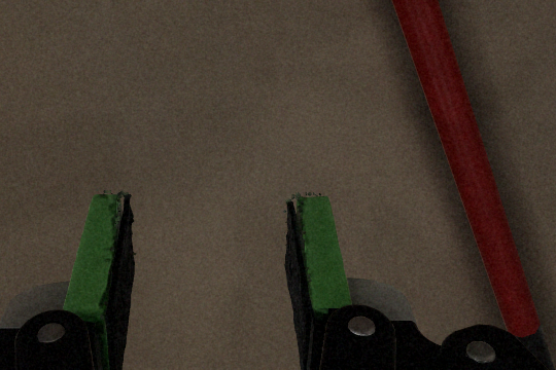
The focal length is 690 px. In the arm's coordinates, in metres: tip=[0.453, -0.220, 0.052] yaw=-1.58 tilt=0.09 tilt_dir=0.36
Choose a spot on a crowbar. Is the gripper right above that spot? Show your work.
Crowbar: at (492, 220)
Spot straight below the gripper: (216, 127)
Offset right in the picture ≈ 0.086 m
Offset up in the picture ≈ -0.027 m
Picture right, in the arm's axes = (cos(yaw), sin(yaw)) = (cos(-1.58), sin(-1.58)) = (-0.009, -1.000)
Picture up, in the arm's axes = (-sin(yaw), cos(yaw)) = (1.000, -0.009)
Move = offset right * picture right + offset up * picture up = 0.086 * (-0.009, -1.000) + (-0.027) * (1.000, -0.009) = (-0.028, -0.086) m
Goal = tip + move = (0.453, -0.220) + (-0.028, -0.086) = (0.425, -0.306) m
Distance to move = sqrt((-0.028)^2 + (-0.086)^2) = 0.090 m
Lined up (within 0.02 m)? 0.090 >= 0.02, so no
